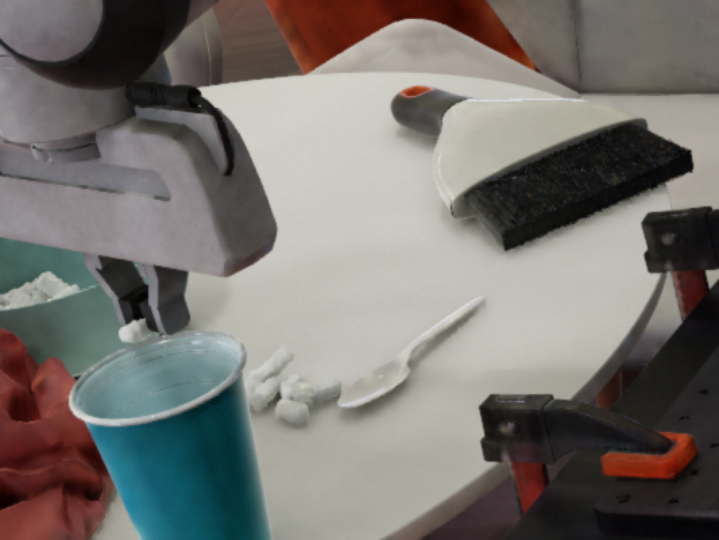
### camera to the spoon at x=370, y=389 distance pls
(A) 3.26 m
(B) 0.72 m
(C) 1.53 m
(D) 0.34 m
(C) 1.53 m

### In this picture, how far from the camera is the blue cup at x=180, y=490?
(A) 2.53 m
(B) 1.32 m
(B) 1.32 m

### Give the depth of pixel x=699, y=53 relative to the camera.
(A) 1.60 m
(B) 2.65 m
(B) 2.65 m

